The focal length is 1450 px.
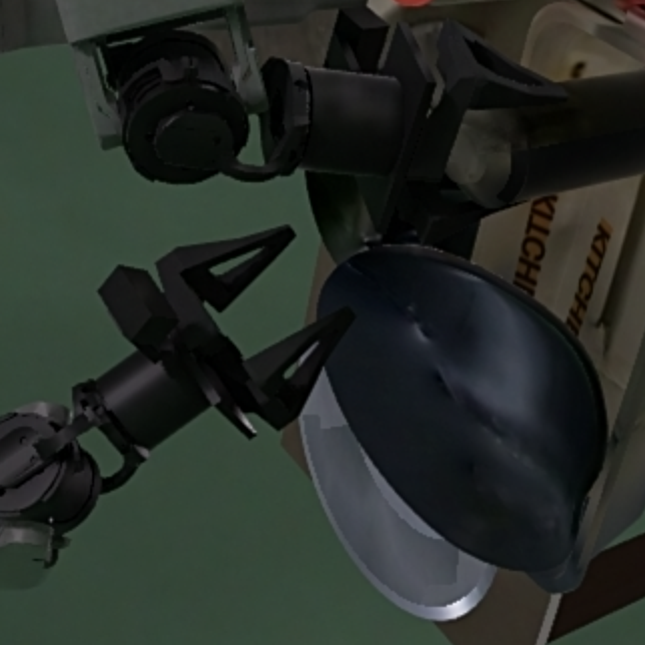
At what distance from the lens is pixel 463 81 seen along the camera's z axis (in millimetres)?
774

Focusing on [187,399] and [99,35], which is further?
[187,399]

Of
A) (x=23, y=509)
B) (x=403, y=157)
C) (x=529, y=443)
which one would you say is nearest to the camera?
(x=403, y=157)

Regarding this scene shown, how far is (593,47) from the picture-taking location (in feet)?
3.03

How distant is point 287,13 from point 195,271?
0.41 m

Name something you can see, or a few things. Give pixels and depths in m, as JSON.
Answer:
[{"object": "black frying pan", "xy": [497, 373], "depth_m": 1.004}]

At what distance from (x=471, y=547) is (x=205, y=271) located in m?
0.28

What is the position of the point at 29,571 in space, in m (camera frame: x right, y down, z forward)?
(-0.190, 0.162, 0.972)

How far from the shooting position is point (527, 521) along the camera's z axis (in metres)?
1.01

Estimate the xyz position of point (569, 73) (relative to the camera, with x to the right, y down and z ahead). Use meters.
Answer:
(0.160, -0.162, 0.928)

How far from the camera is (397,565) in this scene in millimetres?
1278

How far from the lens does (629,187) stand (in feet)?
3.17

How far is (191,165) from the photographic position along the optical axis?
76.9 cm

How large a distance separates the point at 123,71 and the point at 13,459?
258 mm

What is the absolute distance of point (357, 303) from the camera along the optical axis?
3.429 ft

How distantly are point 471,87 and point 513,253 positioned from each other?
241 millimetres

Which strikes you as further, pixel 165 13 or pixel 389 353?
pixel 389 353

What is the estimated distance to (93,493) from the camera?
36.96 inches
